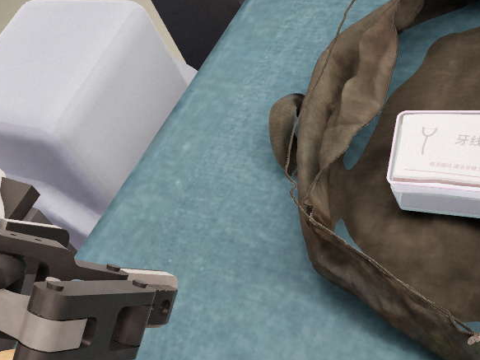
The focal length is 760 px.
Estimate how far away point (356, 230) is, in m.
0.548
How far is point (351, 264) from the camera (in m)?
0.477
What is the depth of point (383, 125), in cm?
59.5
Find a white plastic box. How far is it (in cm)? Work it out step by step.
Position in the image: (453, 144)
Endpoints: (449, 214), (461, 110)
Apparent span = √((461 - 449)² + (214 - 110)²) = 105 px
Actual span ≈ 7.0 cm
Depth = focal length · actual span / apparent span = 760 · 7.0 / 105 = 50.7 cm
